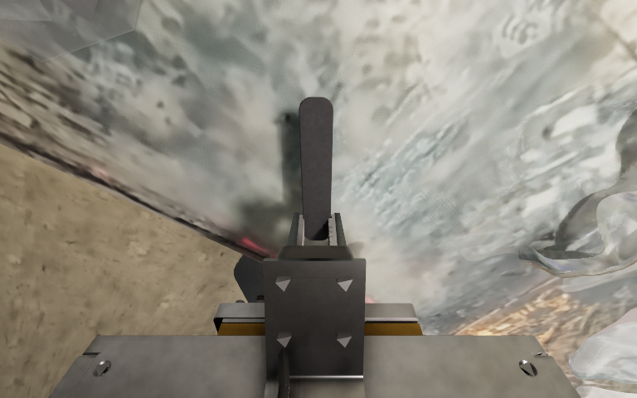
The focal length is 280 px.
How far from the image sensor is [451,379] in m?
0.080

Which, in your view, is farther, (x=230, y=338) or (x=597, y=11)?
(x=597, y=11)

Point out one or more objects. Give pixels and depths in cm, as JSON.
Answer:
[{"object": "short dark grey strap", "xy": [314, 215], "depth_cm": 16.8}]

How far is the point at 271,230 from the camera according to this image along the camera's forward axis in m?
0.245

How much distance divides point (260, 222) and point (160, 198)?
3.24 inches

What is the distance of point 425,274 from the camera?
0.273 metres

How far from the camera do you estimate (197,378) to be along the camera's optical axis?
8.0cm

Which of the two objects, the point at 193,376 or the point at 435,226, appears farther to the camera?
the point at 435,226

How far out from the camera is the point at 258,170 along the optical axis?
0.701ft

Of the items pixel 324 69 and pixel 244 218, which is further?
pixel 244 218

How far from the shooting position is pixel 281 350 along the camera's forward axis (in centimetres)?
7.6

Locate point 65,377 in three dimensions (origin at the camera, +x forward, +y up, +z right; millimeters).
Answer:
(80, -51, -73)

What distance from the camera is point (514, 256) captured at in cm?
26.0

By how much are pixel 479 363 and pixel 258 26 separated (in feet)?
0.624

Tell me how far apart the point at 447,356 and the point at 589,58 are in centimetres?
20.5

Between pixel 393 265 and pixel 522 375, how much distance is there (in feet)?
0.615

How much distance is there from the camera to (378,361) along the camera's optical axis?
0.275 ft

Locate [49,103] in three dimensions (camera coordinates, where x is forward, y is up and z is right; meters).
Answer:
(0.187, 0.064, -0.181)
